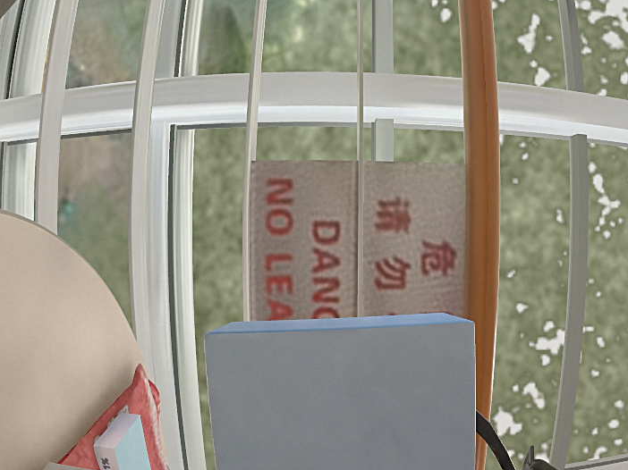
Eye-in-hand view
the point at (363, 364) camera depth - 79 mm
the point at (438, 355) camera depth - 79 mm
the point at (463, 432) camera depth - 77 mm
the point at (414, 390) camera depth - 79 mm
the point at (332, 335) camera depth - 80 mm
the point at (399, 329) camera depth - 80 mm
